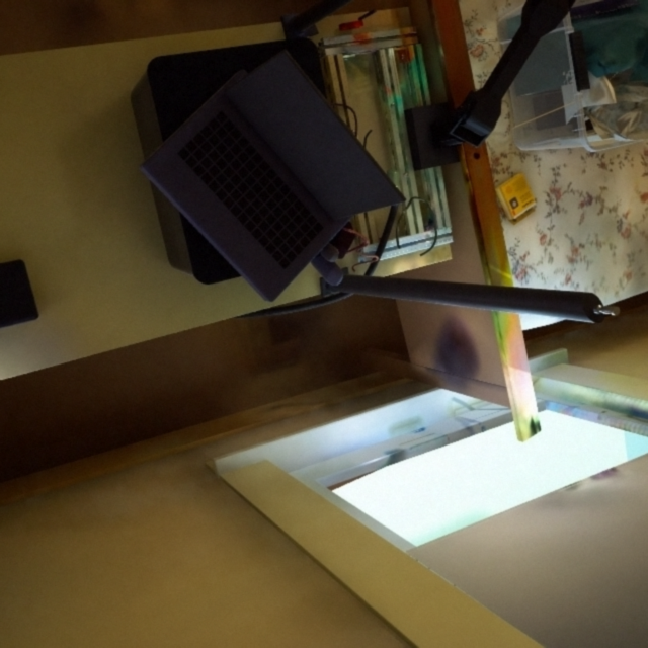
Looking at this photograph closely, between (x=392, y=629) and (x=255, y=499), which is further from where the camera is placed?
(x=255, y=499)

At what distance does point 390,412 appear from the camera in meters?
2.223

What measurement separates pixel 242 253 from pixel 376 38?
2.154 ft

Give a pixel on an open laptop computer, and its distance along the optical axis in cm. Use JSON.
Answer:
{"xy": [238, 185], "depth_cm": 147.2}

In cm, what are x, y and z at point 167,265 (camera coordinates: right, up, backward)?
(-33.1, 12.3, -165.6)

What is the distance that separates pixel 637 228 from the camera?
86.24 inches

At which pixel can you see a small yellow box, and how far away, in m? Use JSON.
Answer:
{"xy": [513, 201], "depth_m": 1.970}

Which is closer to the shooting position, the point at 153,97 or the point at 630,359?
the point at 153,97

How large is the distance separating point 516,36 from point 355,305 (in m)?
1.228

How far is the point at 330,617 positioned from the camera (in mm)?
1287

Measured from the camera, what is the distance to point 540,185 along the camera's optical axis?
2.040 meters

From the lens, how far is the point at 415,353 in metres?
2.357

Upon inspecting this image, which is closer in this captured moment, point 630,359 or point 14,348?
point 14,348

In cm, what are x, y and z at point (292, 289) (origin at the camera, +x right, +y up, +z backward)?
(-7.3, 8.0, -178.1)

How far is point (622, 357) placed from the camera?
245.2 centimetres

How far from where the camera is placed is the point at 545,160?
6.708ft

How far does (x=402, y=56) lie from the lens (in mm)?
1824

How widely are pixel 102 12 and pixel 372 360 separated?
136.0 centimetres

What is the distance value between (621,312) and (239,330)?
1.487 metres
